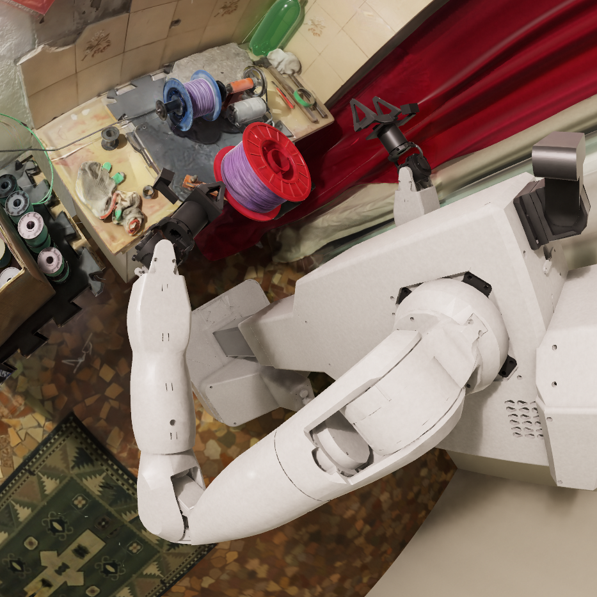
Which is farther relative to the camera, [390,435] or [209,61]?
[209,61]

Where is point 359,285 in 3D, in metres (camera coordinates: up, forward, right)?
(0.019, 0.509, 0.092)

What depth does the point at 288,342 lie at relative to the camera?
803 mm

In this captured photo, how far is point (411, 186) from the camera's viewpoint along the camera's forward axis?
0.725m

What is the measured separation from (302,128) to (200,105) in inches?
18.73

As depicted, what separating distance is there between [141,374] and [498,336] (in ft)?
1.565

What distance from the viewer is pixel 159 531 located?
415 millimetres

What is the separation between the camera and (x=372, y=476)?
310 millimetres

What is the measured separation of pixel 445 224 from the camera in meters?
0.349

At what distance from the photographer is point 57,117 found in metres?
0.726

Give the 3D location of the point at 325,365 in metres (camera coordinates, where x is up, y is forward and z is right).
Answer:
(-0.144, 0.720, 0.058)

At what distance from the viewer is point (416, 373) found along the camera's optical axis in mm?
298

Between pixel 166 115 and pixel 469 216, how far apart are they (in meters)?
0.771

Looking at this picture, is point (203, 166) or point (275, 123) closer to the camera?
point (203, 166)

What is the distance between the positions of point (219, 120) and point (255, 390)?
0.972 metres

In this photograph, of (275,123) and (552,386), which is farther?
(275,123)

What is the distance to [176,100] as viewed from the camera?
2.479 ft
